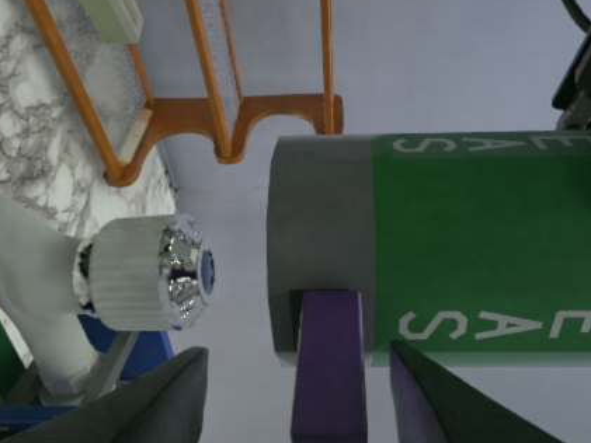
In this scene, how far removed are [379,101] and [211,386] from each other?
1.648 feet

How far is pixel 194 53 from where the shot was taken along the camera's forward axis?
0.77 m

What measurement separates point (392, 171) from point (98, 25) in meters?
0.56

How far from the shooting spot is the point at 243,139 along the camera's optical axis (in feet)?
2.17

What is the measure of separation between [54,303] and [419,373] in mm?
120

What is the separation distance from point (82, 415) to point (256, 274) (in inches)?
27.88

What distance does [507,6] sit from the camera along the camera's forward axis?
0.67 m

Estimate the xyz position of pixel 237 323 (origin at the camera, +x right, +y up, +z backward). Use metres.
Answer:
(-0.084, -0.152, -0.710)

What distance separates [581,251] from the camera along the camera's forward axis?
11.2 cm

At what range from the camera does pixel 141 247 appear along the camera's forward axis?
145mm

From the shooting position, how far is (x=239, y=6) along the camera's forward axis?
0.71m

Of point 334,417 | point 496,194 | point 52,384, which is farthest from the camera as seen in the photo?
point 52,384

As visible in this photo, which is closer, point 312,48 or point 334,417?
point 334,417

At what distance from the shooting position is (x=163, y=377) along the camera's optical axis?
90mm

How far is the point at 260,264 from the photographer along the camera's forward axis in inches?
31.28

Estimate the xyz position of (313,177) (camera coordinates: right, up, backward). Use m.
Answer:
(0.005, 0.011, -0.125)

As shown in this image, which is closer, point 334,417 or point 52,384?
point 334,417

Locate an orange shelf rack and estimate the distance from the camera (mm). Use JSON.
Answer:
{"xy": [104, 77], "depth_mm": 600}
